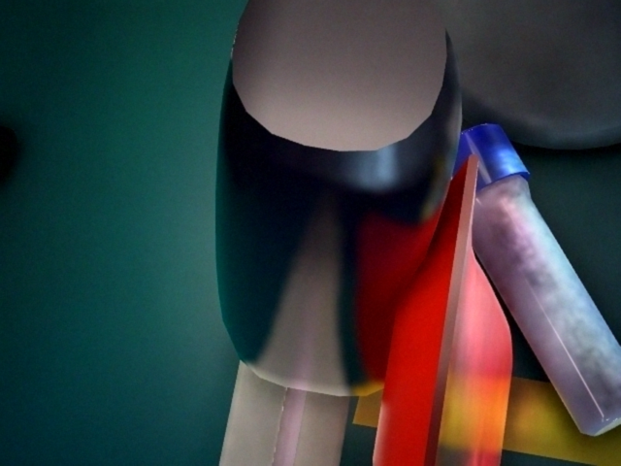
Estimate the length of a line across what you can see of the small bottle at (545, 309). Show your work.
True size ≈ 2.6 cm
Edge pixels: (518, 325), (585, 287)
Size in pixels = √((585 - 518)² + (325 - 287)²) = 77 px
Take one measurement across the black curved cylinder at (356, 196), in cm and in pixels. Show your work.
True size ≈ 5.8 cm
Edge pixels: (215, 188), (444, 201)
Size in pixels = √((444 - 215)² + (201 - 188)²) = 229 px
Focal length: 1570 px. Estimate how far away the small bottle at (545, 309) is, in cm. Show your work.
Distance from the camera = focal length × true size / size in pixels = 1570 × 2.6 / 77 = 53.0 cm
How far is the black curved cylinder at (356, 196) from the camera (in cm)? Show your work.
Distance from the camera = focal length × true size / size in pixels = 1570 × 5.8 / 229 = 39.8 cm
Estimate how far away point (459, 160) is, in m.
0.542
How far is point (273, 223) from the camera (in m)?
0.383
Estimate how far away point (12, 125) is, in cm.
58.2
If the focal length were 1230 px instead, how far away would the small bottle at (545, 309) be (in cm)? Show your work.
Distance from the camera = focal length × true size / size in pixels = 1230 × 2.6 / 77 = 41.5 cm
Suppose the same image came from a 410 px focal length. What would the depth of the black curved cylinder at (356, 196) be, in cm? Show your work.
Distance from the camera = focal length × true size / size in pixels = 410 × 5.8 / 229 = 10.4 cm
